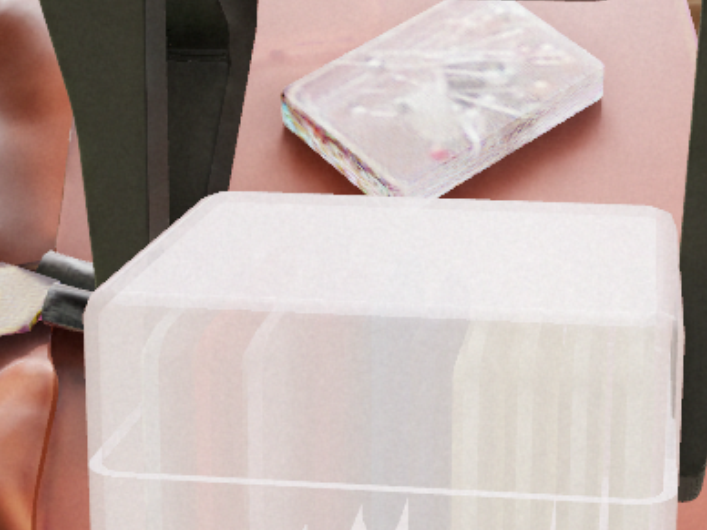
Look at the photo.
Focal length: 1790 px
Does the clear pin box @ column 416, row 130 sit beyond the 70 cm mark from the camera? -> no
At what distance from the camera does the translucent plastic box @ column 263, row 465 appear? I need it in centimetres. Just the number. -> 16.4
Compute the depth of the spot at column 234, row 8 in camera coordinates. I need it in centimetres. Just the number. -> 23.3
What's farther from the viewpoint: the spot at column 532, row 17 or the spot at column 50, row 26? -> spot at column 532, row 17
Tell me the distance from the viewpoint to the spot at column 327, row 79. I need it in centimetres. Just the number. -> 50.1
How far is the spot at column 0, row 102 from where the picture was taken? I need it in centimetres. Just the number. -> 51.5
Depth of the spot at column 50, row 359 minus depth of the spot at column 104, row 266? I need it in centimetres. Just the number. -> 25.5
What's the 3D distance the clear pin box @ column 416, row 130 to the translucent plastic box @ column 263, row 465? I need it in centimetres. Just the number. -> 32.6
